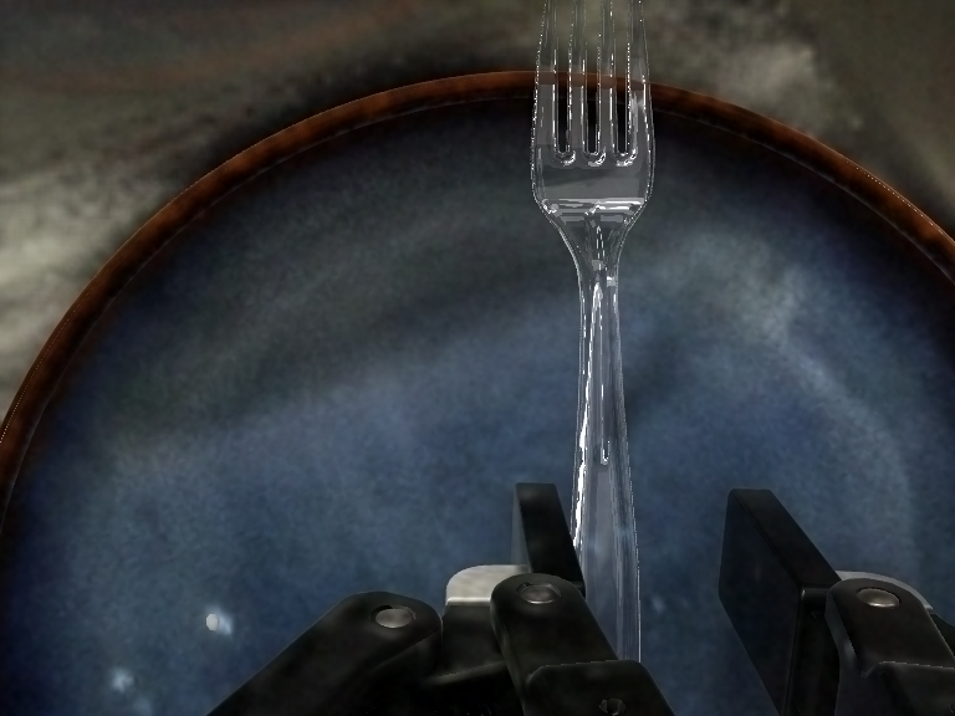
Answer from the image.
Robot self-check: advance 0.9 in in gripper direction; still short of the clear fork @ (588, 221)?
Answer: yep
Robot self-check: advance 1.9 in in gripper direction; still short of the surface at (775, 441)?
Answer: nope
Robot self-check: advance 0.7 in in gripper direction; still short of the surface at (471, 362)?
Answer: yep
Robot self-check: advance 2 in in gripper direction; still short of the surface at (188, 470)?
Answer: nope
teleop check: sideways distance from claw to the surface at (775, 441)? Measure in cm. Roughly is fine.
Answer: 4 cm right
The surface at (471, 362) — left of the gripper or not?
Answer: yep
